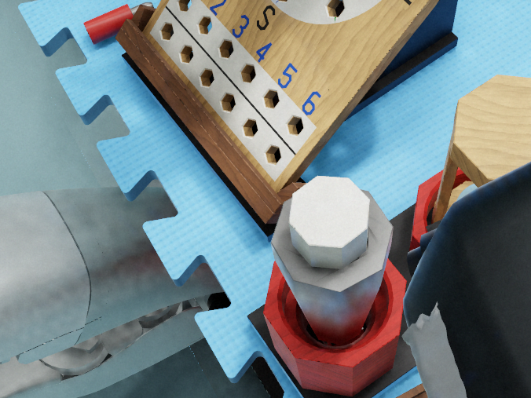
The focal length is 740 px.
width check, the grey octagonal cylinder located at (x=322, y=208) vs 60 millimetres: is it wider Answer: no
If I'm looking through this camera, how far away is the easel located at (x=257, y=209)? In mm, please. Say it as you would aloud. Answer: three hundred forty-four millimetres
In this picture, how far from the camera is the grey octagonal cylinder located at (x=322, y=208)? In mm, please. Say it as you would aloud. Answer: two hundred nineteen millimetres
